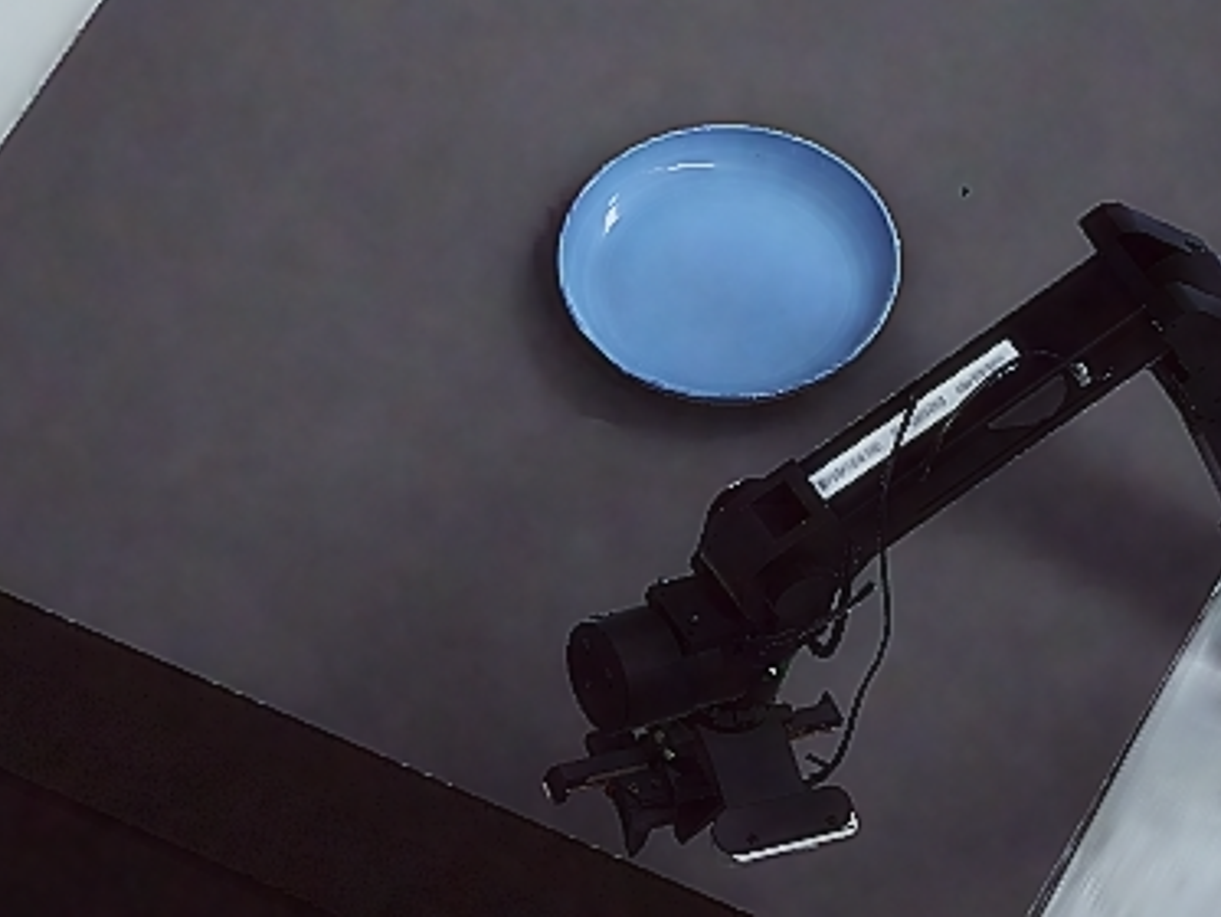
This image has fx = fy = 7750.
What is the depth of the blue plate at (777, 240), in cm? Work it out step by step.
Real span ≈ 19.8 cm
Opposite edges: (557, 265), (899, 265)
Span in the image = 899 − 557 = 342 px
Distance = focal length × real span ÷ span in the image = 7750 × 19.8 ÷ 342 = 448.7 cm
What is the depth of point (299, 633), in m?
4.337
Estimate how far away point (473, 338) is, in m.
4.467
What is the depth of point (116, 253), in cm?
450.7
